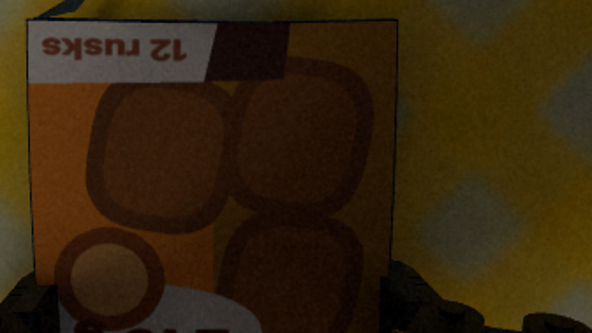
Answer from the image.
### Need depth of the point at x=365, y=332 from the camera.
13.1 cm

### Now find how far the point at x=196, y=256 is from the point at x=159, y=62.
4.7 cm

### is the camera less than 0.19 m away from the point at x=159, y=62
yes

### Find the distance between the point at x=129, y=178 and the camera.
11.3 cm

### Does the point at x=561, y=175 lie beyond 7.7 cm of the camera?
yes

